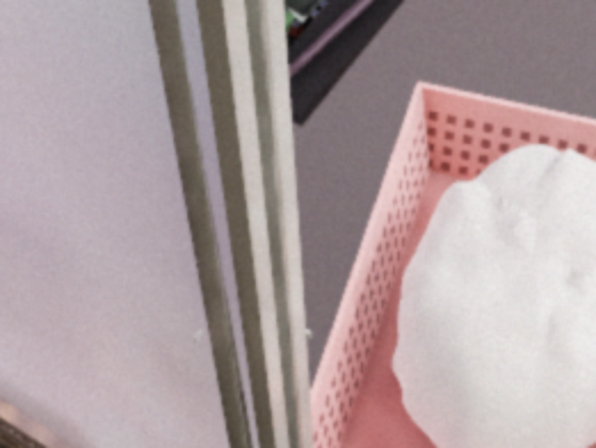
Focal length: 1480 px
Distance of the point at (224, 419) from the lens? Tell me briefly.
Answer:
Estimated at 26.8 inches.
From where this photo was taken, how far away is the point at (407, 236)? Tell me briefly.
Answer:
37.9 inches, roughly.
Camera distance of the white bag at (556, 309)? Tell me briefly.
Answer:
Maybe 31.5 inches.
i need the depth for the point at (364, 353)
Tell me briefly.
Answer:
Roughly 35.6 inches.
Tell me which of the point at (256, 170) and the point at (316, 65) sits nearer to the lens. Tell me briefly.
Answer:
Should be the point at (256, 170).
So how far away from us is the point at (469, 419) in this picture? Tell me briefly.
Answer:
I'd say 31.4 inches.
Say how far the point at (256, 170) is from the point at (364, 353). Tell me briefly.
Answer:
About 16.6 inches, straight-line.
